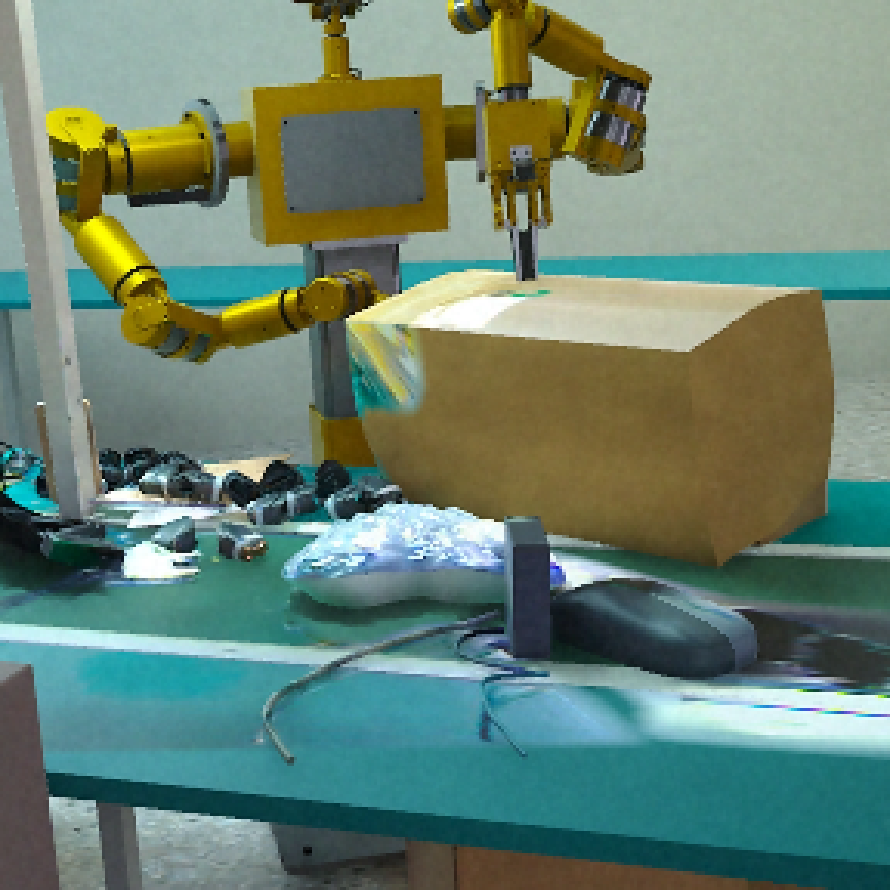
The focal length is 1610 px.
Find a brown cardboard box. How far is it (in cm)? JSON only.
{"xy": [727, 446], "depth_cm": 186.6}
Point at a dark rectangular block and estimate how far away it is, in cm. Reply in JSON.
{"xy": [536, 582], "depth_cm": 162.1}
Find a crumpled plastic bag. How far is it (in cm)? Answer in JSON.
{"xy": [369, 548], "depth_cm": 184.2}
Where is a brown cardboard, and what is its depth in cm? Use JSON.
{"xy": [820, 495], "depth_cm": 203.9}
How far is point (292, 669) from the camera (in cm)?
165.8
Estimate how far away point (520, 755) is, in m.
1.408
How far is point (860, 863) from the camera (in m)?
1.193
